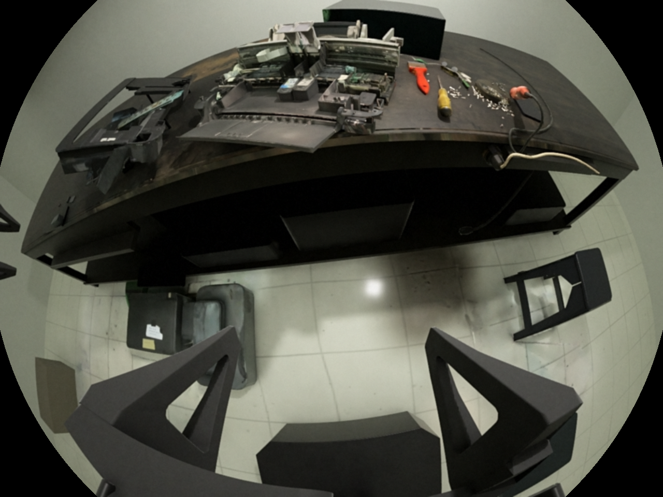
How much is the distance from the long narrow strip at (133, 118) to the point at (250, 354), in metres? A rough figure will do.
0.93

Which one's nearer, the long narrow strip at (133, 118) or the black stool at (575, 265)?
long narrow strip

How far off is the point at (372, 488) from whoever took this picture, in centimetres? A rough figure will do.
47

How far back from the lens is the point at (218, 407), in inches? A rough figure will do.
3

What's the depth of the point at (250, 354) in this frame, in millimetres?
873

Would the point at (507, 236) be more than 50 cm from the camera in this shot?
yes

